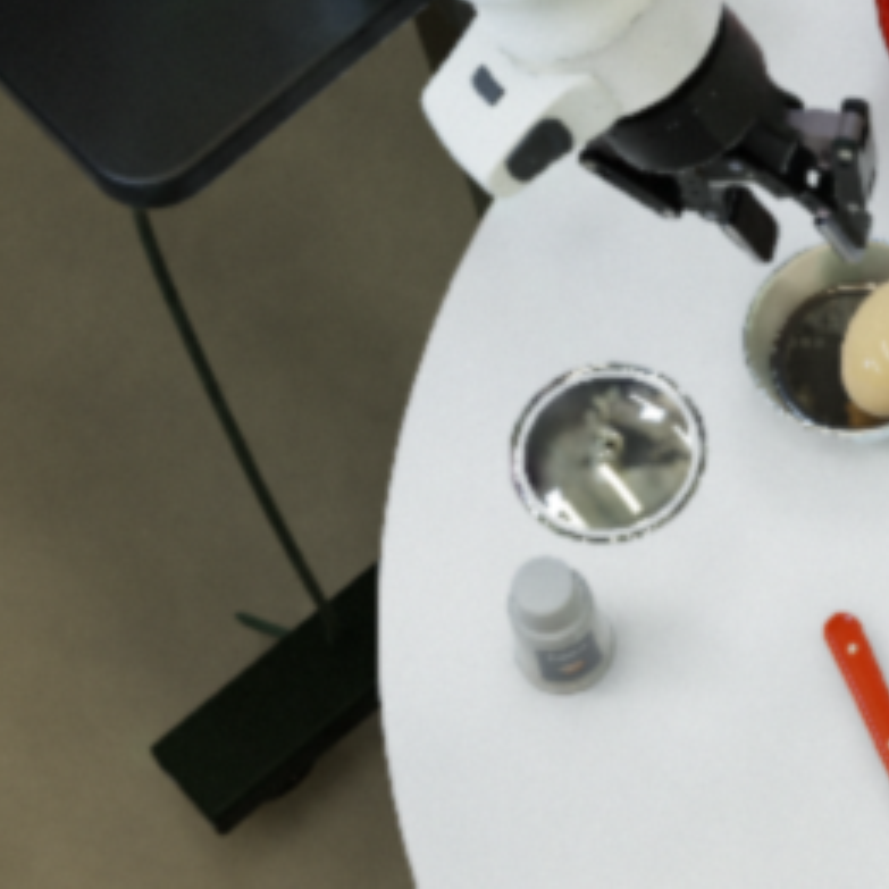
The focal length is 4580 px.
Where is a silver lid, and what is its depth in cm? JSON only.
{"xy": [580, 441], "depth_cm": 209.8}
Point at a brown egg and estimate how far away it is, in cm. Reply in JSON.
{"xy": [887, 345], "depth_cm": 204.6}
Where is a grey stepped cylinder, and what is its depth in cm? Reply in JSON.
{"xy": [580, 655], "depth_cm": 202.2}
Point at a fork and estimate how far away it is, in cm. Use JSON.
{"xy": [853, 648], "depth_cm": 202.0}
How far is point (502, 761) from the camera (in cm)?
203.9
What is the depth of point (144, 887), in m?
2.82
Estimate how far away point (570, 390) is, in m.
2.12
